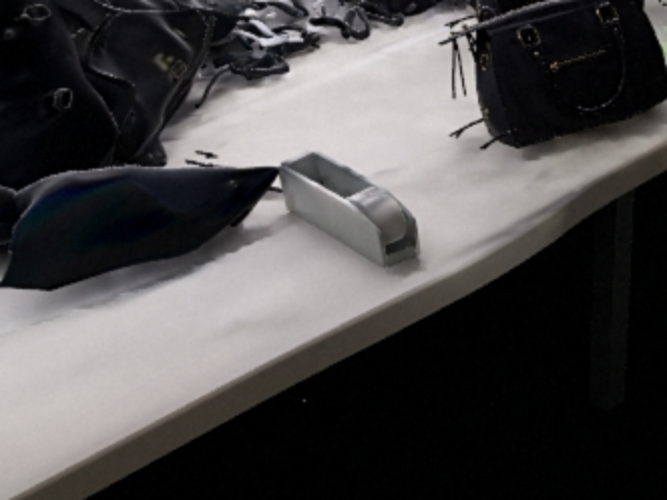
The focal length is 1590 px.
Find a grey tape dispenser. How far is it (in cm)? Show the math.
Position in the image: (302, 177)
Edge pixels: (279, 164), (421, 251)
Apparent span = sqrt((421 - 279)^2 + (251 - 164)^2) = 167 px
True span: about 25.5 cm
Distance from the camera = focal length * true span / apparent span = 1590 * 25.5 / 167 = 242.8 cm
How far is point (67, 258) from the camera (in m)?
2.257
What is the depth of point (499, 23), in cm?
260.2
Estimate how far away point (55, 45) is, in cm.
255.8
